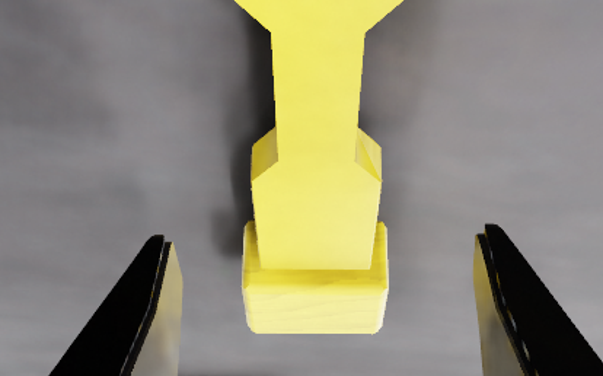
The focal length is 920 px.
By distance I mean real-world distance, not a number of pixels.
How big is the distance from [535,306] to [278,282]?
0.055 meters

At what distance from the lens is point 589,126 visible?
0.426 feet

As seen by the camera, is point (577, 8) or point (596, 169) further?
point (596, 169)

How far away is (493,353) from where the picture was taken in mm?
109

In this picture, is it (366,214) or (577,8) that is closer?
(577,8)

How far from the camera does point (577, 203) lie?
15.1cm

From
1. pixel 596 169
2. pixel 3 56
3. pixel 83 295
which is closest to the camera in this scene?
pixel 3 56

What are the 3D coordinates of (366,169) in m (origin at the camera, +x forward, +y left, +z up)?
(0.123, -0.009, 0.002)

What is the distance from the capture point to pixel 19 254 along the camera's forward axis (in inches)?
6.78

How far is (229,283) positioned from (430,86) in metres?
0.077

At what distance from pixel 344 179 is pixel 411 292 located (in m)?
0.067

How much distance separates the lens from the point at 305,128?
0.115 metres

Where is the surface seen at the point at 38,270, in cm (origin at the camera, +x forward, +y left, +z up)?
(17.9, 5.1, -1.6)

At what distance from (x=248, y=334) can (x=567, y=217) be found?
0.278ft

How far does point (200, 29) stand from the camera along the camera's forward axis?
0.367ft

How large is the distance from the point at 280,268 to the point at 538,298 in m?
0.055

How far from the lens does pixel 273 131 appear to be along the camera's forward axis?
0.125 m

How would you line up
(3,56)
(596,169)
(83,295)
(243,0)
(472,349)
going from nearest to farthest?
(243,0)
(3,56)
(596,169)
(83,295)
(472,349)

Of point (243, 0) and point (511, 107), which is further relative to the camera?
point (511, 107)

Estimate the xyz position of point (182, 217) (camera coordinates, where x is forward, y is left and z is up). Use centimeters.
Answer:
(15.8, 2.0, -0.5)

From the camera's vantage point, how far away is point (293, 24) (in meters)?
0.098

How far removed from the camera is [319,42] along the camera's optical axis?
0.100 metres
